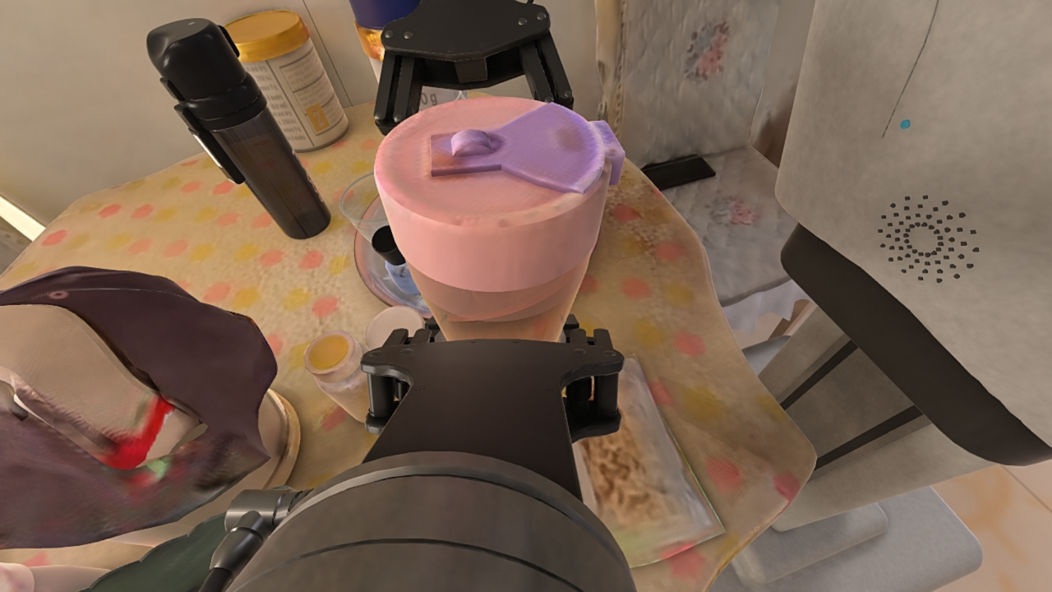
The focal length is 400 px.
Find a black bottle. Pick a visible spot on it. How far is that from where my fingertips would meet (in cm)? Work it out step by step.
Where the fingertips would meet: pixel (503, 332), depth ≈ 20.7 cm
Black bottle: pixel (265, 157), depth ≈ 47.0 cm
Ahead = object depth − fingertip depth = 47.0 − 20.7 = 26.3 cm
Right of the fingertips ≈ -29.4 cm
Down from the fingertips ≈ -18.1 cm
Total distance = √(ahead² + right² + down²) = √(26.3² + (-29.4)² + (-18.1)²) = 43.4 cm
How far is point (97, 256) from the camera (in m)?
0.585
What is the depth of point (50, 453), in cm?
22.1
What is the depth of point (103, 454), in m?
0.226
